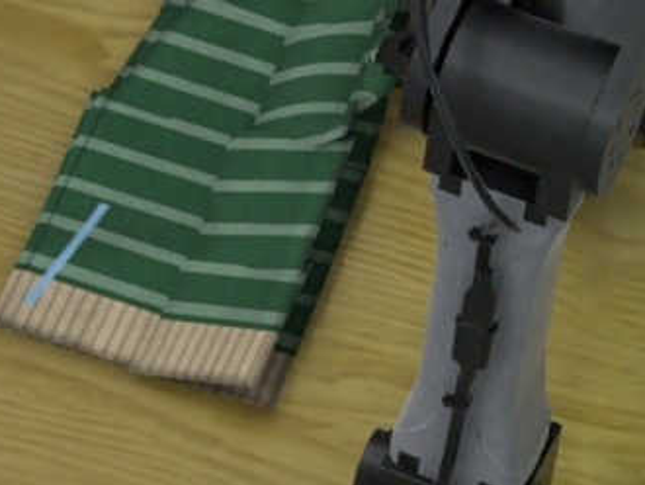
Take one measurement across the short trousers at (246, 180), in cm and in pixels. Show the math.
Real size ~ 14.8 cm
Edges: (81, 117), (347, 220)
Size in the image = sqrt((347 - 81)**2 + (220 - 117)**2) = 285 px
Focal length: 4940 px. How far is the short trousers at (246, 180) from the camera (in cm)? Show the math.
Distance = focal length * real size / size in the image = 4940 * 14.8 / 285 = 256.5 cm
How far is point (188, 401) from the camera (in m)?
2.45
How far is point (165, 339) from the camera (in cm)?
245.6
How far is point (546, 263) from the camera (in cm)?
213.0
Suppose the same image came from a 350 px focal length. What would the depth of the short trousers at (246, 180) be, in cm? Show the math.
Distance = focal length * real size / size in the image = 350 * 14.8 / 285 = 18.2 cm
